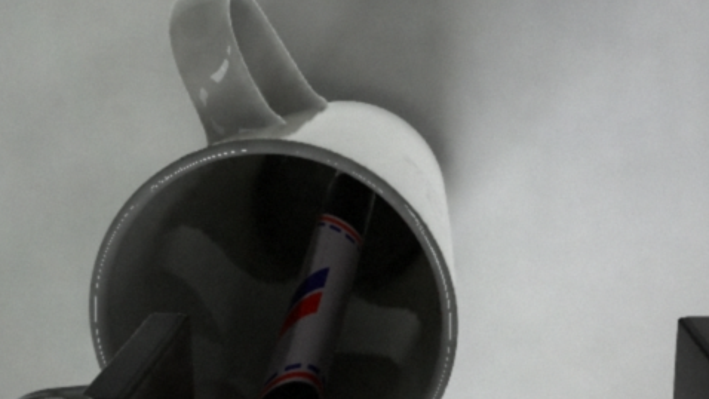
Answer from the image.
Comparing the point at 282,358 and the point at 527,229, the more distant object is the point at 527,229.
In terms of distance to the camera, between the point at 648,330 and the point at 195,346 the larger belongs to the point at 648,330.
The distance from the camera to the point at 119,312 is 22.4 cm.
The camera is separated from the point at 51,287 by 35.7 cm.
The z-distance from the camera to the point at 407,376 is 23.9 cm.
Measured in 3D, the distance from the point at 282,358 to the point at 51,287 is 15.9 cm.
The Euclidean distance from the point at 648,330 to the point at 527,229 measures 5.8 cm.
